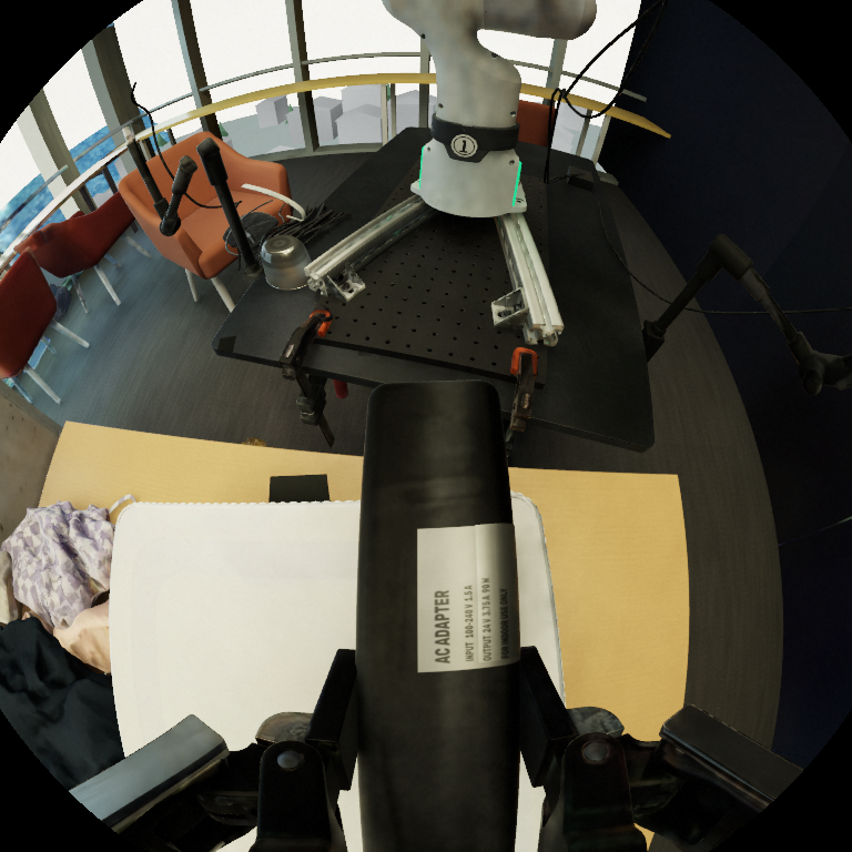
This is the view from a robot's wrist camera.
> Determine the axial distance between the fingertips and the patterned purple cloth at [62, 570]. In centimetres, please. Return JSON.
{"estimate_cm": 11.8}
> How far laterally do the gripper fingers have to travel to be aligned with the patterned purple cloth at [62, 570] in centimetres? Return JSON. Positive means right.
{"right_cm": -39.1}
